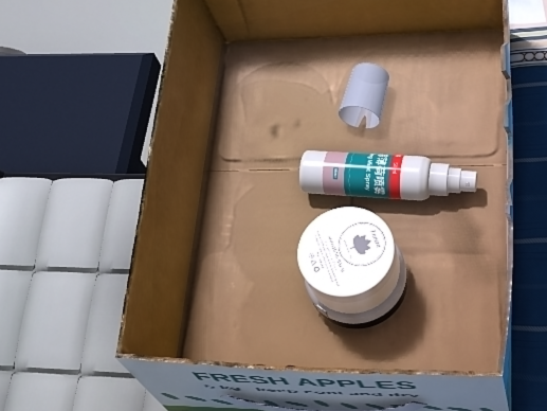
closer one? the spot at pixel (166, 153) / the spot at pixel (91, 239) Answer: the spot at pixel (166, 153)
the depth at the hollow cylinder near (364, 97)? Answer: 771 millimetres
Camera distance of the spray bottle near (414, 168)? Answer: 731 millimetres
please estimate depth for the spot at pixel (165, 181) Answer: 725 millimetres
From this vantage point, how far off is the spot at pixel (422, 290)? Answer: 722 millimetres
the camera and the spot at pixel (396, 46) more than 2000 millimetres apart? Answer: nope
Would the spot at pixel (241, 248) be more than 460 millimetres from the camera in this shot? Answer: yep
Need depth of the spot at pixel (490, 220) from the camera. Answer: 735 millimetres
